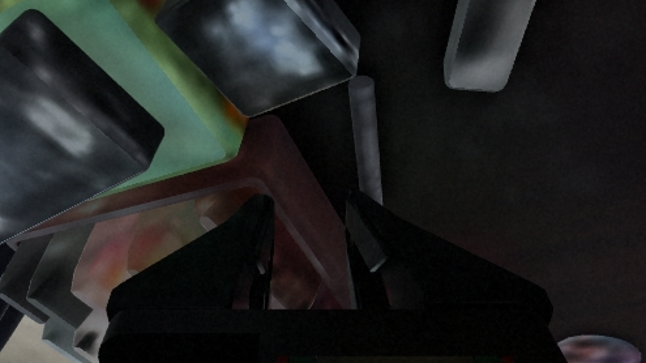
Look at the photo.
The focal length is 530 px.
Prompt: what is distance of the black flat case @ (13,132) to the camera
Answer in a sentence.
Response: I'd say 6.5 inches.

Prompt: How far from the camera would you say the grey eraser @ (487,21) is? Tell me briefly.
Response: 6.7 inches or so.

Prompt: please estimate depth for the spot at (617,361)
Tell me briefly.
Response: 13.0 inches or so.

Prompt: The thin grey rod @ (366,137): how much farther than the spot at (161,129)? Answer in a sentence.
Response: That's about 1.4 inches.

Prompt: What is the distance between the camera and the small glossy block @ (227,29)? Tell me briefly.
Response: Close to 6.4 inches.

Prompt: Guess how far the spot at (210,188) is from the lens. Answer in a sentence.
Response: I'd say 8.0 inches.

Prompt: Quick one: depth of the spot at (471,327)? Tell me briefly.
Response: Looks like 3.2 inches.

Prompt: the depth at the spot at (359,353)? Tell me briefly.
Response: Roughly 3.0 inches.

